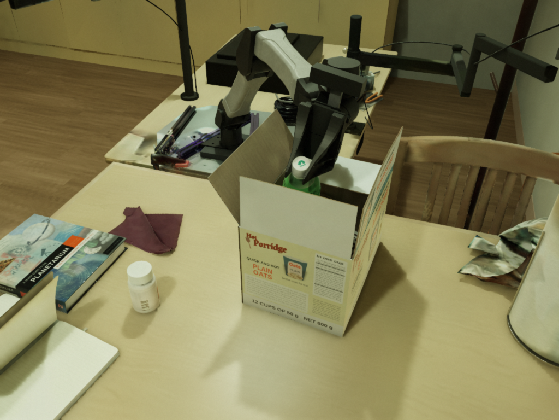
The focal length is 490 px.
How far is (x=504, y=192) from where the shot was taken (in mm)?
1282

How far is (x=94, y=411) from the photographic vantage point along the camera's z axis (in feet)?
2.498

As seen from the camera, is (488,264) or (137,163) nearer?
(488,264)

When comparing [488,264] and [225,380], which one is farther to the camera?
[488,264]

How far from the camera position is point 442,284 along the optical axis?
3.259 feet

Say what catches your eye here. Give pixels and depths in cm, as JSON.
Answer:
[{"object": "chair", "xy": [485, 151], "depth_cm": 125.1}, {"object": "dark purple cloth", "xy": [162, 230], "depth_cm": 111.5}, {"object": "box", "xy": [322, 287], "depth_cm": 83.1}, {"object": "white pill bottle", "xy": [142, 303], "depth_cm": 90.2}]

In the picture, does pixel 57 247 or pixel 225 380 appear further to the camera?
pixel 57 247

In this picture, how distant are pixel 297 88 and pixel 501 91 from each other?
2.574ft

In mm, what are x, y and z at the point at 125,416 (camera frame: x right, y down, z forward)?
(-236, 315, 756)

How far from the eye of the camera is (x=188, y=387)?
79.7 cm

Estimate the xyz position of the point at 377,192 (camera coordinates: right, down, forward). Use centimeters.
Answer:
(16.8, -3.0, 84.7)

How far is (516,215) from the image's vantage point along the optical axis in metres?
1.293

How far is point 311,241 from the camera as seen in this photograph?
0.783 m

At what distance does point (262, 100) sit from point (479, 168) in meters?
0.815

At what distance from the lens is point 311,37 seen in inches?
81.88

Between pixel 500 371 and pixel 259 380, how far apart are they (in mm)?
407

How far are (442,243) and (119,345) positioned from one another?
70.2cm

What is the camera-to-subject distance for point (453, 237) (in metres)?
1.115
